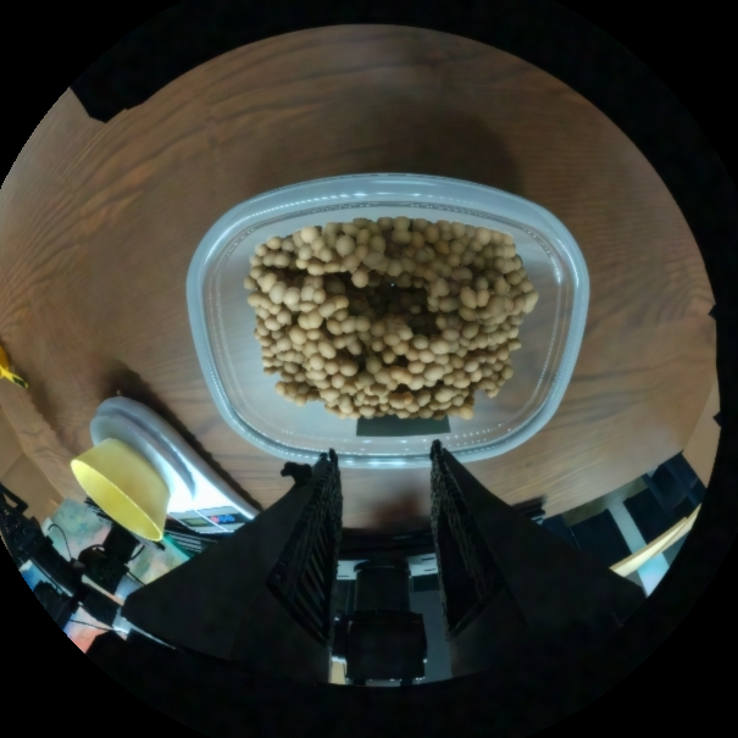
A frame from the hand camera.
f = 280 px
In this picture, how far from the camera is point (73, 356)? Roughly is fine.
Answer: 0.19 metres
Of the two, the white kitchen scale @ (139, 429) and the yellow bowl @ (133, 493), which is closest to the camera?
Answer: the yellow bowl
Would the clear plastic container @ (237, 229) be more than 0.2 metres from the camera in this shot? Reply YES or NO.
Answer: NO
